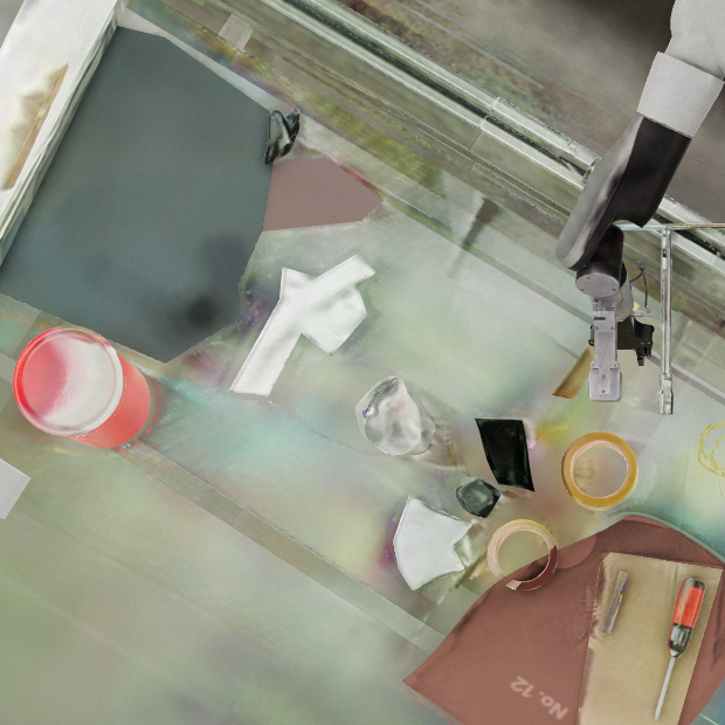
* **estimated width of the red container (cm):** 15
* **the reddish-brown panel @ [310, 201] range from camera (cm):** 335
